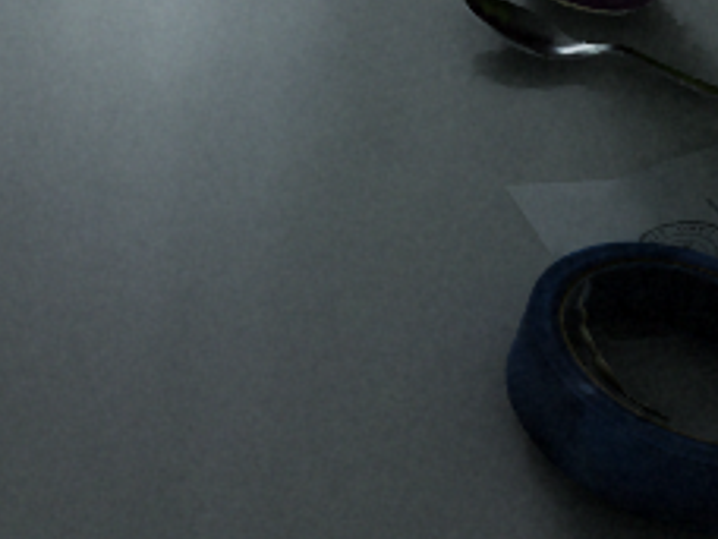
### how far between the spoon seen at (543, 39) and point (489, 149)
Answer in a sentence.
I get 0.091 metres.

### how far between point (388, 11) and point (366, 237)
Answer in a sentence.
I get 0.162 metres.

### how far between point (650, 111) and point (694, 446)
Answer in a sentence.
I get 0.219 metres.

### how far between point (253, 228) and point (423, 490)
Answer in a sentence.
I get 0.116 metres.

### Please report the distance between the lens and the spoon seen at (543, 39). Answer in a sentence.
Its depth is about 0.566 metres.

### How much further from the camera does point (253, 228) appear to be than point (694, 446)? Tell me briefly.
Estimated 0.079 metres.

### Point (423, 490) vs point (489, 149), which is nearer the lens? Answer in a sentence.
Point (423, 490) sits closer.

